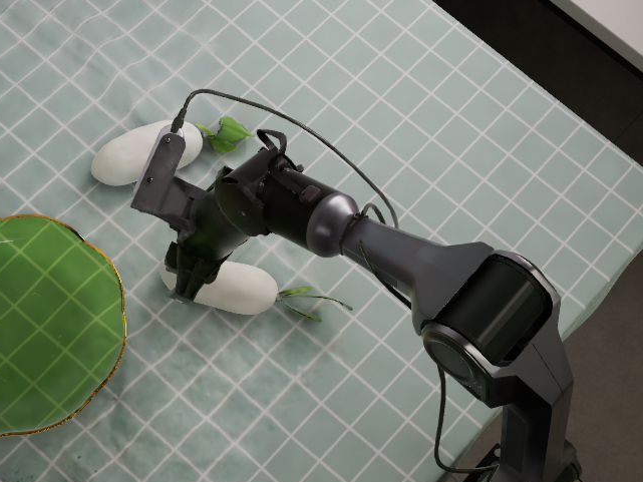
Depth of the spot at 521,473 from the viewer? Use metres. Round it.
Estimated at 1.1 m.
The spot at 6,111 — depth? Use metres. Round it.
Around 1.5 m.
How far does the camera sit from the spot at 186,153? Use metres. Round it.
Around 1.4 m.
How far into the scene is the spot at 567,174, counting from the camera? Use metres. Round it.
I'd estimate 1.5 m.
What's the depth of the spot at 277,340 in this frame? Use metres. Round it.
I'd estimate 1.4 m.
is the spot at 228,21 closer than 3 m to the camera
True or false?
True
